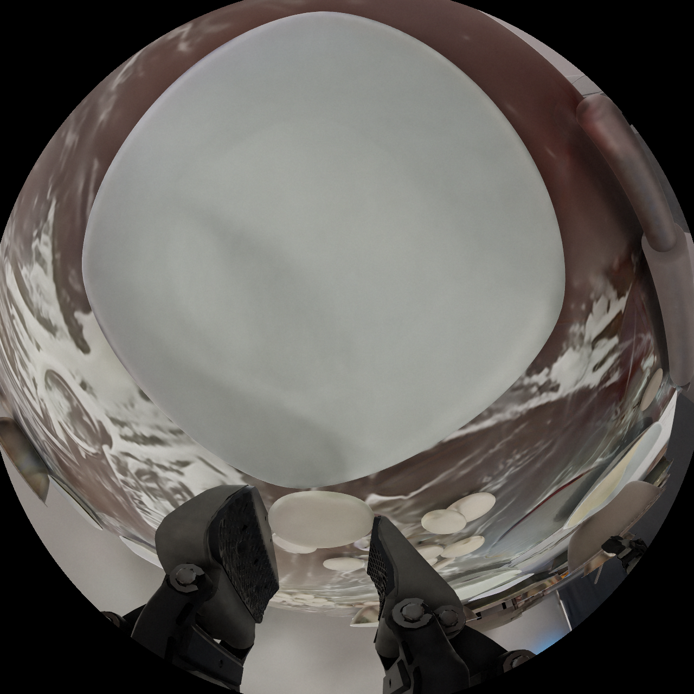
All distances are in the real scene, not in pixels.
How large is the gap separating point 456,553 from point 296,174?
0.328m

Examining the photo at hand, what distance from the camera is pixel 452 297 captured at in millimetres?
84

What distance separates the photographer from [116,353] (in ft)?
0.267

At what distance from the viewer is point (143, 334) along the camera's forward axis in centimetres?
8.5

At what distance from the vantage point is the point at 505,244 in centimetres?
7.1

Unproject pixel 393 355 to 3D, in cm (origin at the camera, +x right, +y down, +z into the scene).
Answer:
(1.8, 0.3, 9.4)

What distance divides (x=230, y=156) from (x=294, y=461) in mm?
130

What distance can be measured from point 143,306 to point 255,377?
61mm

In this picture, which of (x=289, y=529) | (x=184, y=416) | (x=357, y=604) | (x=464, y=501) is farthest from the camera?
(x=357, y=604)

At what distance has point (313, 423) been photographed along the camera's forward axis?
0.342 feet

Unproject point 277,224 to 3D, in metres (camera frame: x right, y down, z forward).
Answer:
(-0.024, -0.042, 0.076)

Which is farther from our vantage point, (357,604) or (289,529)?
(357,604)

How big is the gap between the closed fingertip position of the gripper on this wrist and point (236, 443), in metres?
0.052

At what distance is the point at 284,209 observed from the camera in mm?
74

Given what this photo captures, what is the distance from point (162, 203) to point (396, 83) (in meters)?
0.097

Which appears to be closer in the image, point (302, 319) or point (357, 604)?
point (302, 319)

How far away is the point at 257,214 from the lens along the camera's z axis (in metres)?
0.074

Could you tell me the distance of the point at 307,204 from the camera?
7.3 centimetres

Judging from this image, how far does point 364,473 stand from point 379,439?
1.9 cm

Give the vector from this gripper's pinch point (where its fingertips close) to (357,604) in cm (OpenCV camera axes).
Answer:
(3.1, 44.7, 22.5)

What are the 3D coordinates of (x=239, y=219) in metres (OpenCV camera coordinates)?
(-0.038, -0.045, 0.075)

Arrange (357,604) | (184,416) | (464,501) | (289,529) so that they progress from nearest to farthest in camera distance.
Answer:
(289,529) → (184,416) → (464,501) → (357,604)

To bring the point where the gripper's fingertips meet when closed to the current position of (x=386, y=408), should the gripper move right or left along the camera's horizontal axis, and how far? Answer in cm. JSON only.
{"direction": "right", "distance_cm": 2.7}

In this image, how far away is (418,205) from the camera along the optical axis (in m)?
0.073

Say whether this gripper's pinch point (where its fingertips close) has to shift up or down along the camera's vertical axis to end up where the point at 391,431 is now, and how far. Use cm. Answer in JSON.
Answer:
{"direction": "up", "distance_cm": 3.4}

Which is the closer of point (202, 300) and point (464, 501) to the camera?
point (202, 300)
